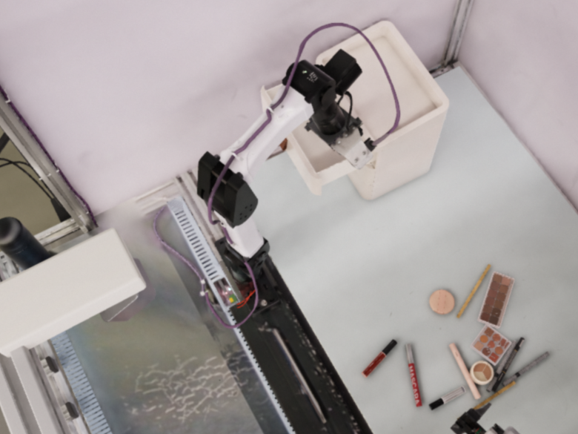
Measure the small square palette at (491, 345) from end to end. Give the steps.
Actual size ≈ 6.9 cm
Edges: (477, 334), (503, 354)
Size in pixels = sqrt((503 - 477)^2 + (354 - 334)^2) = 33 px
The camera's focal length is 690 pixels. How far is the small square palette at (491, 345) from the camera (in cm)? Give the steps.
Depth = focal length * actual size / size in pixels = 690 * 6.9 / 33 = 144.3 cm
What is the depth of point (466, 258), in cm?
163.4
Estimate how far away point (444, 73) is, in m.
1.886
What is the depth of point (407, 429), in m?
1.462
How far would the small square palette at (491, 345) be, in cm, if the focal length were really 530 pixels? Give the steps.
Depth = focal length * actual size / size in pixels = 530 * 6.9 / 33 = 110.8 cm
